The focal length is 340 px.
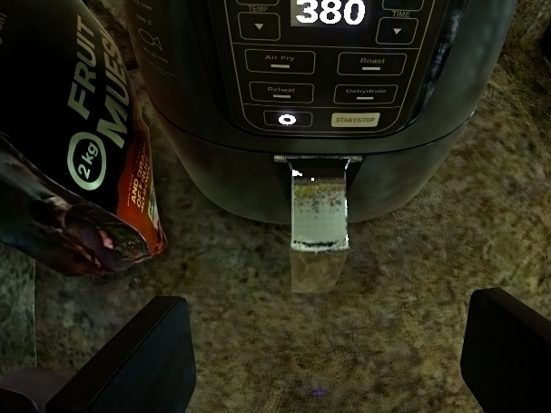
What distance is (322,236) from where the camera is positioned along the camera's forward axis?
0.176 metres

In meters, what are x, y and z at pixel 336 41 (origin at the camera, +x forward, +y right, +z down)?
(0.114, 0.022, -0.060)

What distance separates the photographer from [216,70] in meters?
0.139

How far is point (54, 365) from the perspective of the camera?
307 mm

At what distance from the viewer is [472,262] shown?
32.0 cm

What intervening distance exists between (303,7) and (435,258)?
29.7cm

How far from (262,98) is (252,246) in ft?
0.710

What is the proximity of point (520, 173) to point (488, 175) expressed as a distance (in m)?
0.051

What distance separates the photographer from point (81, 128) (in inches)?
8.43

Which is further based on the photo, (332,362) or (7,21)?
(332,362)

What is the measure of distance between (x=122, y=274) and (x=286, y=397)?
207 mm

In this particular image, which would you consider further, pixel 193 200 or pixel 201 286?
pixel 193 200

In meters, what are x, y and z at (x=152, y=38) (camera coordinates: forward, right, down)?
(0.136, -0.056, -0.075)

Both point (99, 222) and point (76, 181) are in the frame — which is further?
point (99, 222)

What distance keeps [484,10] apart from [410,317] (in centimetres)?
28.1

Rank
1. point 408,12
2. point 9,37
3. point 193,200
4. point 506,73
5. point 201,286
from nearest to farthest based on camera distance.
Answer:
point 408,12 < point 9,37 < point 201,286 < point 193,200 < point 506,73

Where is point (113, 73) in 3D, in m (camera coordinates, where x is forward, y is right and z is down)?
(0.262, -0.142, -0.113)

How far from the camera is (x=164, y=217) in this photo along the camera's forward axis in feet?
1.181

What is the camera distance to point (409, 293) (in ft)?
1.034

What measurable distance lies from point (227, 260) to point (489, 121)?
0.368 metres

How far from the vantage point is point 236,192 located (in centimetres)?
25.1

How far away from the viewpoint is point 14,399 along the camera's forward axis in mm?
25

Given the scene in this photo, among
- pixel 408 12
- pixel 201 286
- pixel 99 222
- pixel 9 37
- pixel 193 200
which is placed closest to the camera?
pixel 408 12
